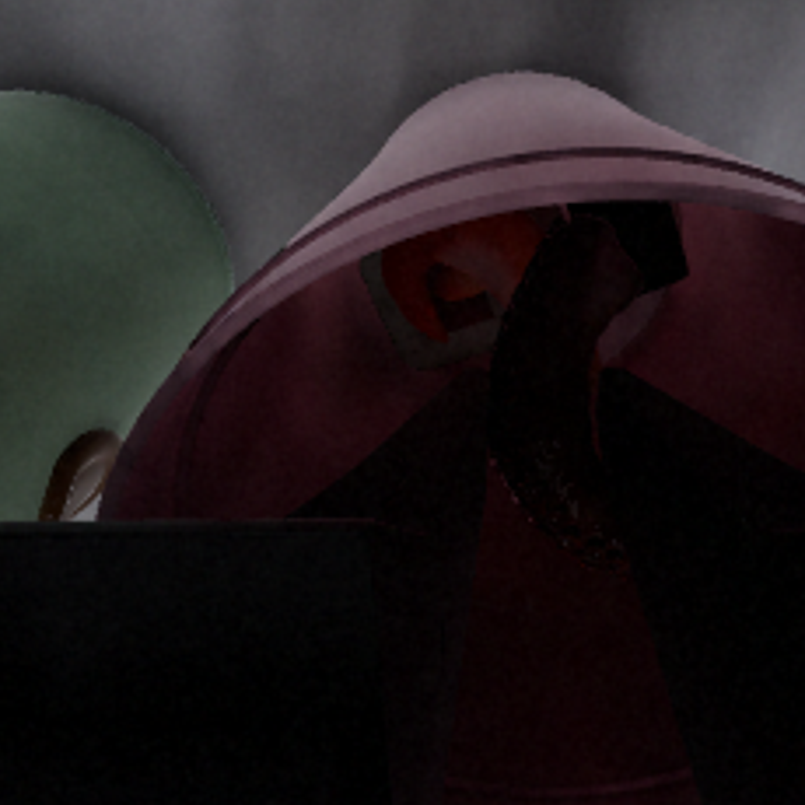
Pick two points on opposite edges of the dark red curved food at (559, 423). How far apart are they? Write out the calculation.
Real span ≈ 5.5 cm
Opposite edges: (554, 542), (570, 217)
Apparent span = √((570 - 554)² + (542 - 217)²) = 325 px
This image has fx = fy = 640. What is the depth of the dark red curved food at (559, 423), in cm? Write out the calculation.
Depth = focal length × real span / apparent span = 640 × 5.5 / 325 = 10.8 cm
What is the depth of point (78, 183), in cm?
15.6
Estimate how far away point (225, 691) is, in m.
0.042
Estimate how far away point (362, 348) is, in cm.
18.2
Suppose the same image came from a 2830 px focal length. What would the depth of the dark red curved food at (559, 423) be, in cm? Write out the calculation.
Depth = focal length × real span / apparent span = 2830 × 5.5 / 325 = 47.9 cm
